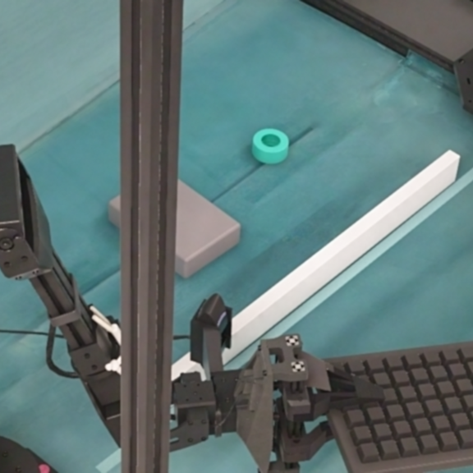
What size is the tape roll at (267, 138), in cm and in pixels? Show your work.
Actual size ≈ 4.2 cm
Edges: (253, 146), (288, 146)
Size in pixels = 288 - 253 = 35 px
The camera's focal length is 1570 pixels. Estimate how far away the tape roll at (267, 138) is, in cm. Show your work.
Depth = focal length * actual size / size in pixels = 1570 * 4.2 / 35 = 188.4 cm
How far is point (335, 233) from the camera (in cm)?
182.8
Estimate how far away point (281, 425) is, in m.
1.431
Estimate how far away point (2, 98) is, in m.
1.841
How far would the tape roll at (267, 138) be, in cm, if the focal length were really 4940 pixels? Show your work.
Depth = focal length * actual size / size in pixels = 4940 * 4.2 / 35 = 592.8 cm
